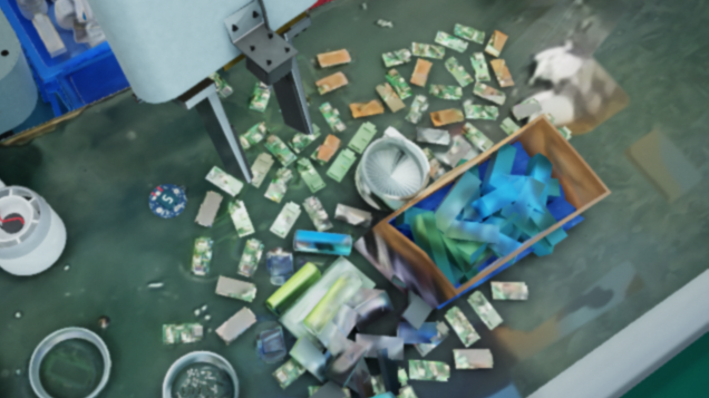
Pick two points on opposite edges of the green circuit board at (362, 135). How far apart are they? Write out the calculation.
Real size ≈ 3.3 cm
Opposite edges: (353, 150), (372, 123)
Apparent size = √((372 − 353)² + (150 − 123)²) = 33 px
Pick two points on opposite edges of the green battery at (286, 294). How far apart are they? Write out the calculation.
Real size ≈ 5.2 cm
Opposite edges: (270, 310), (316, 267)
Apparent size = √((316 − 270)² + (310 − 267)²) = 63 px
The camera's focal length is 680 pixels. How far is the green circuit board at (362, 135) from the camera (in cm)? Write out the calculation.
Depth = focal length × real size / apparent size = 680 × 3.3 / 33 = 68.0 cm
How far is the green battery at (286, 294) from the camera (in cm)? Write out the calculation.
Depth = focal length × real size / apparent size = 680 × 5.2 / 63 = 56.1 cm
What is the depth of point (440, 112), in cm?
66.1
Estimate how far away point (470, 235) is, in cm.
56.8
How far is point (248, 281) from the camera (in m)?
0.572
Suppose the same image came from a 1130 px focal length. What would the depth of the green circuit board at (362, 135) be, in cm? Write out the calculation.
Depth = focal length × real size / apparent size = 1130 × 3.3 / 33 = 113.0 cm
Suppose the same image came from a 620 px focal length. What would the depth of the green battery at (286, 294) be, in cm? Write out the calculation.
Depth = focal length × real size / apparent size = 620 × 5.2 / 63 = 51.2 cm
